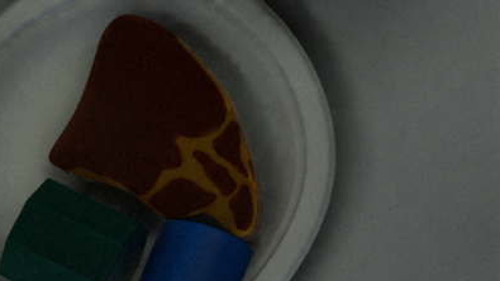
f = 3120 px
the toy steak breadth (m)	0.07
